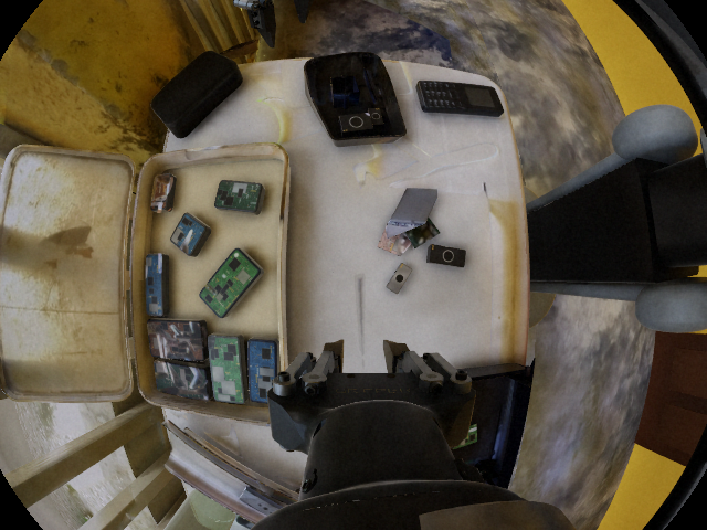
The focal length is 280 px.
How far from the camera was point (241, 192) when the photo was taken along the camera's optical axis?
282 mm

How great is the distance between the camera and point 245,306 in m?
0.291

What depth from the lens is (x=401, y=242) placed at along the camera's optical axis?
301 millimetres

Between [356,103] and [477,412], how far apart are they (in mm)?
407

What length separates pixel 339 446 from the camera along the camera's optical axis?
0.064m

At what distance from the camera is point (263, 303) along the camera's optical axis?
0.292 metres

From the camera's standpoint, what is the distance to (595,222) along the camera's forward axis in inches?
12.07

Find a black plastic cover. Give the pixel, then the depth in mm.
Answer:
(360, 87), 306 mm

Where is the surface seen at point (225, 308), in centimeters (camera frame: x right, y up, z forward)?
(-13.5, -4.6, 27.5)

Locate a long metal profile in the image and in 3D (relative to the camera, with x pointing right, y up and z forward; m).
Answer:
(222, 477), at (-0.168, -0.272, 0.260)

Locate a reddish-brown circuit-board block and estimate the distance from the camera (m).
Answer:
(171, 335), 0.270 m

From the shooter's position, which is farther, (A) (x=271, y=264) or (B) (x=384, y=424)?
(A) (x=271, y=264)

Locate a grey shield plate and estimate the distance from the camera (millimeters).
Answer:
[407, 213], 299 millimeters

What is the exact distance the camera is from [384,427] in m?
0.068

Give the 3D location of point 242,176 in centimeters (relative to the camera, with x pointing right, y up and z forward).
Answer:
(-12.9, 10.3, 29.8)

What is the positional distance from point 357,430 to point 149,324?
1.038ft

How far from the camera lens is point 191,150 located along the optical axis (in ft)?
0.854

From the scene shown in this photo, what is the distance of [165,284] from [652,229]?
58.4cm

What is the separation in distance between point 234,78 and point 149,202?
0.191 meters

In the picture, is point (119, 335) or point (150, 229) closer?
point (119, 335)

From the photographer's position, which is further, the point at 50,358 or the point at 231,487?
the point at 231,487
